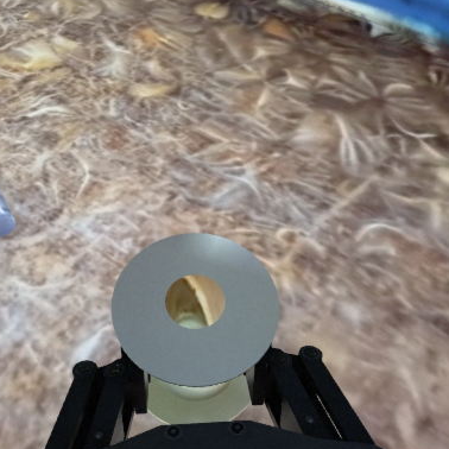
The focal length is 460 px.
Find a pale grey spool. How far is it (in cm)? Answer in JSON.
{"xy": [191, 316], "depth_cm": 17.4}
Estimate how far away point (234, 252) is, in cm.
15.6
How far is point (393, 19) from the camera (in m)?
0.390
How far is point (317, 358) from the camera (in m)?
0.144
